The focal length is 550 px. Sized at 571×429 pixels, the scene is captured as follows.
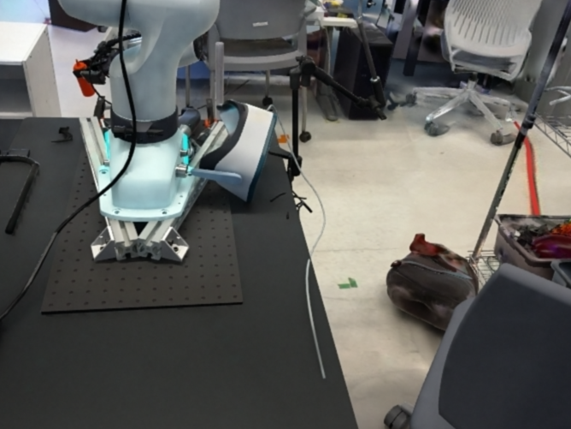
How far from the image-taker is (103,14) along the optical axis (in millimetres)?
851

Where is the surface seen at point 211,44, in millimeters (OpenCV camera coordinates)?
(-333, -766, 2497)

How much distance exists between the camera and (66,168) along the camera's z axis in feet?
3.794

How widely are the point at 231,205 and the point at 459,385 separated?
1.747 feet

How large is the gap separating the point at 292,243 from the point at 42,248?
0.437 meters

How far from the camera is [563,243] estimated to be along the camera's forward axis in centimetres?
185.2

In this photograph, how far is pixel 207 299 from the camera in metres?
0.881

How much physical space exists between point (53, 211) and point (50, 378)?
39.0 centimetres

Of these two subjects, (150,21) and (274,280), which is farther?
(274,280)

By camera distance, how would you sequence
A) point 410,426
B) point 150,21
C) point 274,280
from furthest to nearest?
point 410,426, point 274,280, point 150,21

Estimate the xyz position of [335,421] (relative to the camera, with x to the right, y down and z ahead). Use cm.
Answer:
(6.6, 27.4, 72.9)

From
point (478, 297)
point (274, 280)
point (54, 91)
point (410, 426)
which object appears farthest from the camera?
point (54, 91)

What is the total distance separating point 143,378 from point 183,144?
1.491ft

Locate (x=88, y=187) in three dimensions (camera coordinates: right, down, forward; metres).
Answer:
(-0.388, -0.052, 1.091)

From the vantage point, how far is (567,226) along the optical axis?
77.02 inches

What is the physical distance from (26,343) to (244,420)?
13.08 inches

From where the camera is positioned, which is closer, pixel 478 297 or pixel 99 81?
pixel 478 297

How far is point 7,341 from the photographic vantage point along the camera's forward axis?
30.96 inches

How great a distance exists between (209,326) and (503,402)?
1.566ft

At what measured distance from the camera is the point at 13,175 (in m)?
1.119

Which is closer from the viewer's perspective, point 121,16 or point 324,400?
point 324,400

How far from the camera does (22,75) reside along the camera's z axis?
169.7cm

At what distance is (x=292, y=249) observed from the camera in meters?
1.009
